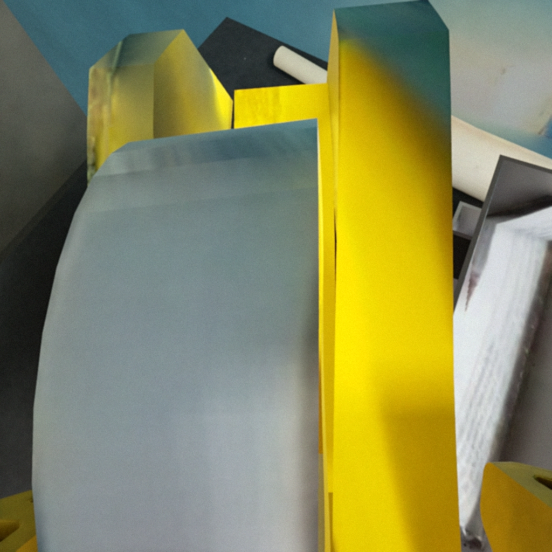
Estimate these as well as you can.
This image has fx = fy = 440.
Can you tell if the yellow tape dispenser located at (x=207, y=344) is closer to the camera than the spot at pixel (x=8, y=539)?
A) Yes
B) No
A
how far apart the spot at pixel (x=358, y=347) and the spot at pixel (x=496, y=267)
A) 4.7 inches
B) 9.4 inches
B
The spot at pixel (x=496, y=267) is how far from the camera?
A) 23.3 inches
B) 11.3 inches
B
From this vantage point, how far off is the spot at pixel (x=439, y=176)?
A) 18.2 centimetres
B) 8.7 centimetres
B
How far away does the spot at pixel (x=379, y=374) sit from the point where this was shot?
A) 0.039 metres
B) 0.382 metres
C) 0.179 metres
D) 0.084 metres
D
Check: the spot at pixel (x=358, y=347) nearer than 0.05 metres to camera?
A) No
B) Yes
A
